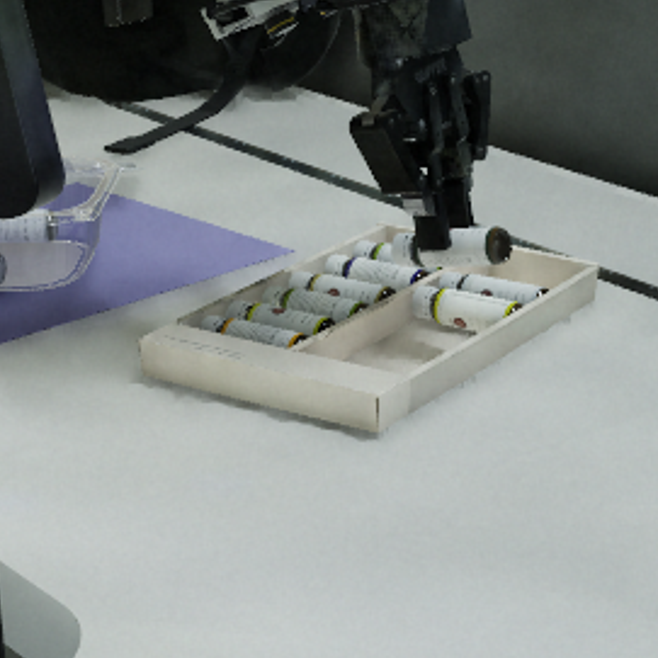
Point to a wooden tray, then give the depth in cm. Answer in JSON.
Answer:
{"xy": [379, 387], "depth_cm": 132.9}

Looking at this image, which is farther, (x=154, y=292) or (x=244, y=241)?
(x=244, y=241)

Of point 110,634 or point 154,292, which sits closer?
point 110,634

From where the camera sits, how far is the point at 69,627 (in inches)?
43.81

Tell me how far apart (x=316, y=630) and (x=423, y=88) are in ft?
1.348

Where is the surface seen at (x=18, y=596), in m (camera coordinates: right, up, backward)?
(-0.161, -0.138, -1.147)

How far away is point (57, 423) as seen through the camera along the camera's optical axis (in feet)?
4.450

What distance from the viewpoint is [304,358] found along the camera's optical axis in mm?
1376

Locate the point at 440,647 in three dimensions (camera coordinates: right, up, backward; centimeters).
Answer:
(5.4, -15.5, -108.6)

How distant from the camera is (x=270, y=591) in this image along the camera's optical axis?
1.144 meters

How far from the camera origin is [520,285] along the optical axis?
149.7 centimetres

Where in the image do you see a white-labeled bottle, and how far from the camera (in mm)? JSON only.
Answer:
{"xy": [481, 246], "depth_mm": 1399}

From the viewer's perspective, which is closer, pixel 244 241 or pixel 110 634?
pixel 110 634

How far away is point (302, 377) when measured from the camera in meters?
1.346

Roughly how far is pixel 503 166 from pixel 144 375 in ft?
1.739

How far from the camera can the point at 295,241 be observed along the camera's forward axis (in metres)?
1.680

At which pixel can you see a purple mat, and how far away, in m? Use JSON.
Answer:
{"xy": [142, 246], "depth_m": 1.668}

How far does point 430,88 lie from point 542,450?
9.43 inches

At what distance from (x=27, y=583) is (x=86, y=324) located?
15.29 inches

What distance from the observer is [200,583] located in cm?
115.3
